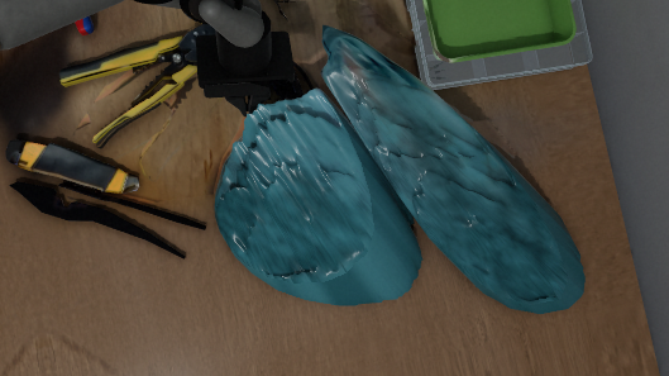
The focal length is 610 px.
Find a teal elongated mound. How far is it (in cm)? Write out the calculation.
Pixel: (380, 99)
Edges: (406, 206), (480, 133)
Span in the image = sqrt((480 - 406)^2 + (206 - 133)^2) = 104 px
Physical span ≈ 12.3 cm
Distance from the camera = focal length * physical span / span in the image = 610 * 12.3 / 104 = 72.1 cm
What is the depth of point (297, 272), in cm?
73.3
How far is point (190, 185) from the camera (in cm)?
74.2
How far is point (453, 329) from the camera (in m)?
0.763
